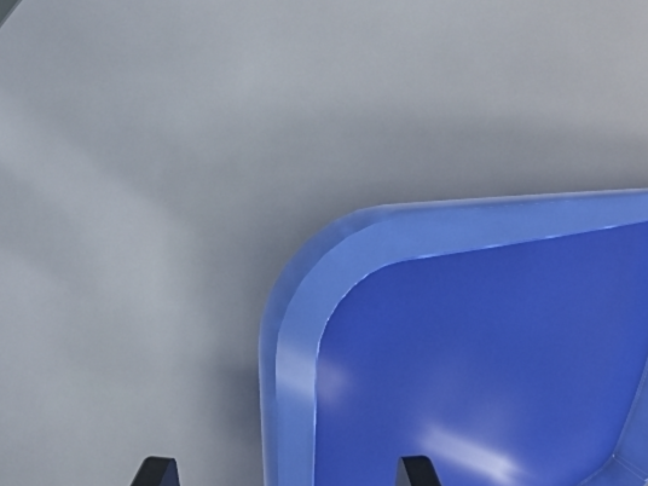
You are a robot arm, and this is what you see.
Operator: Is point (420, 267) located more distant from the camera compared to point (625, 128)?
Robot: No.
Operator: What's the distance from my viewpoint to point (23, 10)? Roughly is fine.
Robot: About 10 centimeters.
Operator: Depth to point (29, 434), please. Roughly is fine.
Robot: About 13 centimeters.
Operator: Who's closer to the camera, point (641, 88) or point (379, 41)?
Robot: Point (379, 41).
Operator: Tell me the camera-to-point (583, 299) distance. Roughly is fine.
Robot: About 25 centimeters.
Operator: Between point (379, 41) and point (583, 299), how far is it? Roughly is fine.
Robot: About 19 centimeters.
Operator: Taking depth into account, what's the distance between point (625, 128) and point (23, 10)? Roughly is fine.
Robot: About 29 centimeters.
